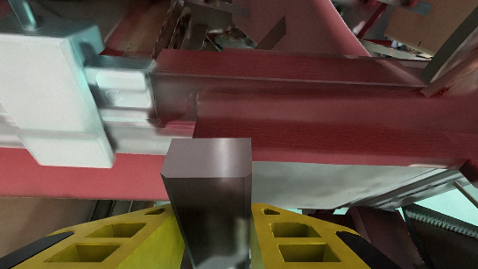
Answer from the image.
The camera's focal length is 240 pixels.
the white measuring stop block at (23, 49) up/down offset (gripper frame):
5.9 centimeters up
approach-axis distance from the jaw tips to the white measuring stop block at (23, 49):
4.8 centimeters
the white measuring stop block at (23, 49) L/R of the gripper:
left
